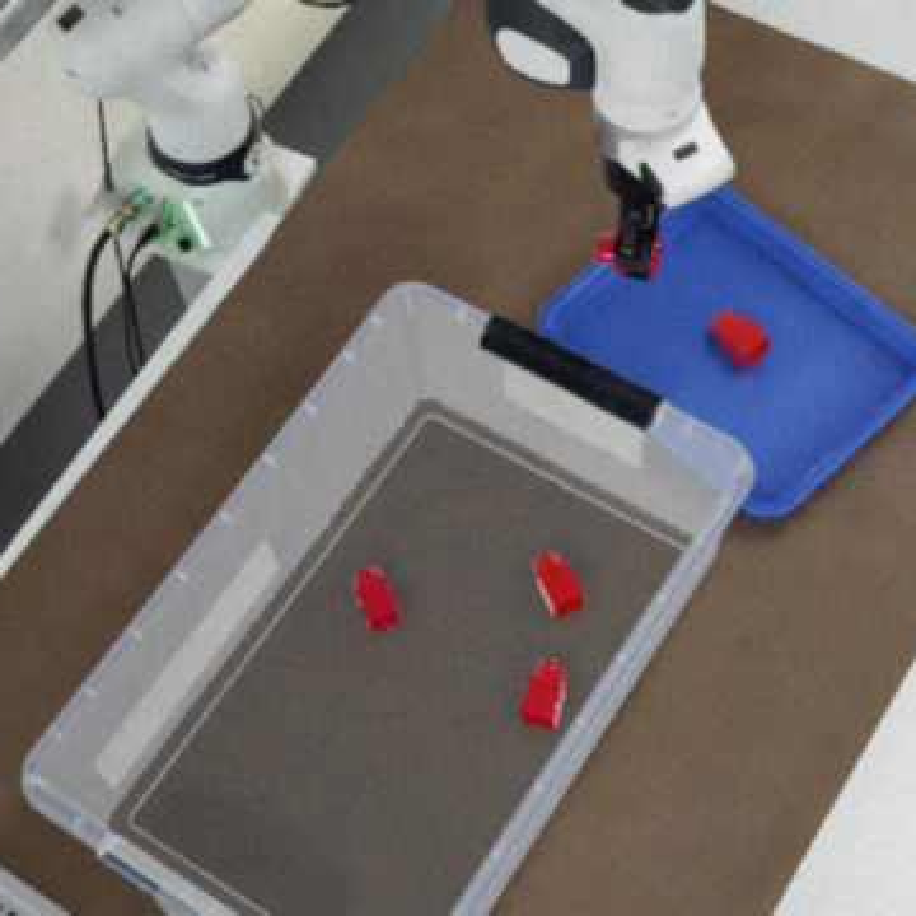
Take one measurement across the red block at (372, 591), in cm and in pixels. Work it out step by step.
Actual size ≈ 6.2 cm
Edges: (363, 567), (387, 628)
Size in pixels = √((387 − 363)² + (628 − 567)²) = 66 px
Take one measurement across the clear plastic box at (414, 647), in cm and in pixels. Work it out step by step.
Actual size ≈ 39.6 cm
Edges: (226, 501), (576, 773)
Size in pixels = √((576 − 226)² + (773 − 501)²) = 443 px
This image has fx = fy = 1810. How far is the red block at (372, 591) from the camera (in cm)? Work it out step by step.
Depth = focal length × actual size ÷ size in pixels = 1810 × 6.2 ÷ 66 = 170.0 cm
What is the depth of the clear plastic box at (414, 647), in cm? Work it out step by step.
Depth = focal length × actual size ÷ size in pixels = 1810 × 39.6 ÷ 443 = 161.8 cm
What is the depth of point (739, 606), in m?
1.697
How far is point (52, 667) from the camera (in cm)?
172.4
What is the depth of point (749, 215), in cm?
186.7
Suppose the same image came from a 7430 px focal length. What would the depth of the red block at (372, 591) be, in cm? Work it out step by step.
Depth = focal length × actual size ÷ size in pixels = 7430 × 6.2 ÷ 66 = 698.0 cm
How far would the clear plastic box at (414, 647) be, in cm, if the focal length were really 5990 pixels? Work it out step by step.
Depth = focal length × actual size ÷ size in pixels = 5990 × 39.6 ÷ 443 = 535.4 cm
